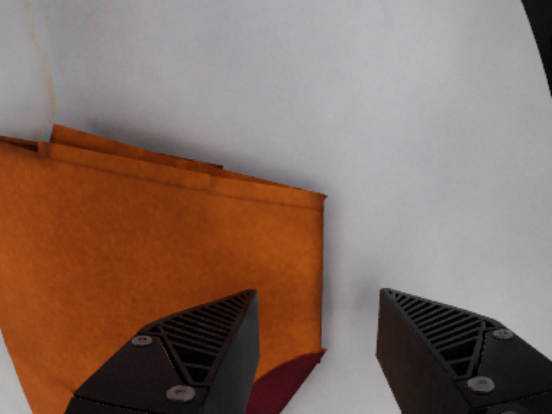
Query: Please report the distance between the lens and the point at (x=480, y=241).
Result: Approximately 14.0 centimeters.
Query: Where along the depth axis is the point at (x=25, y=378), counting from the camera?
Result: Approximately 18.8 centimeters.
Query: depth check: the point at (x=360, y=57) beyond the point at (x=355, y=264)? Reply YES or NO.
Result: NO.
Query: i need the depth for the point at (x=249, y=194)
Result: Approximately 12.8 centimeters.
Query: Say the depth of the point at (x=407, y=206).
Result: Approximately 13.8 centimeters.
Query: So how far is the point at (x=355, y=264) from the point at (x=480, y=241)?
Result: Approximately 5.9 centimeters.
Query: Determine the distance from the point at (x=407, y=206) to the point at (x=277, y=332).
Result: Approximately 7.9 centimeters.
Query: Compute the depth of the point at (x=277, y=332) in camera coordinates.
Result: Approximately 15.2 centimeters.
